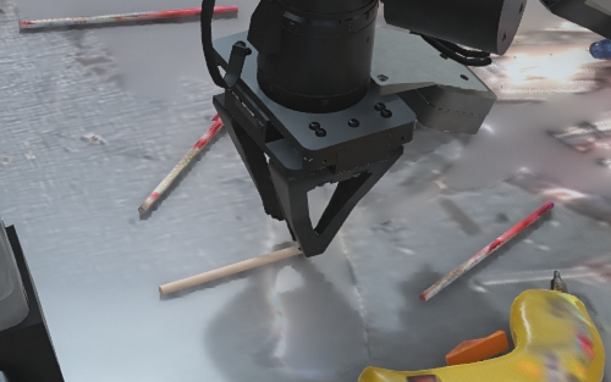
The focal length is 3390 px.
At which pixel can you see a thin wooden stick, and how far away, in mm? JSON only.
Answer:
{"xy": [170, 288], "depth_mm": 1741}

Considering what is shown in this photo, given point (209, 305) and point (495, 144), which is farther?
point (495, 144)

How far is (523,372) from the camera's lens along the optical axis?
1.683 m

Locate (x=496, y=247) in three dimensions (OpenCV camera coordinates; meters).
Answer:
(0.101, 0.030, 1.789)

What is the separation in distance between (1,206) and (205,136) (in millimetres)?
125

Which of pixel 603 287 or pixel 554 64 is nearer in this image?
pixel 603 287

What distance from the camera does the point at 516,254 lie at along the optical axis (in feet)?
5.878

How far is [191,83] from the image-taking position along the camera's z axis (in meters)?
1.888

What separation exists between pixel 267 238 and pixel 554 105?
0.682 ft

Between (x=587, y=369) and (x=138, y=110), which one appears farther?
(x=138, y=110)

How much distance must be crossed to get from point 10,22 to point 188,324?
0.901ft

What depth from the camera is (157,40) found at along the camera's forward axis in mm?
1917

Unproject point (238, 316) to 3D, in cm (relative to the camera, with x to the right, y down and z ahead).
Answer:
(-3.4, 6.4, 173.4)

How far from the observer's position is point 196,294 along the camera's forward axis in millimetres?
1745

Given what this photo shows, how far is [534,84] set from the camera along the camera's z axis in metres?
1.912

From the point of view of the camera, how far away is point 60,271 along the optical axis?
1.751m

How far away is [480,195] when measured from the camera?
1.829m

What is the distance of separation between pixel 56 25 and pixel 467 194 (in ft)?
0.861
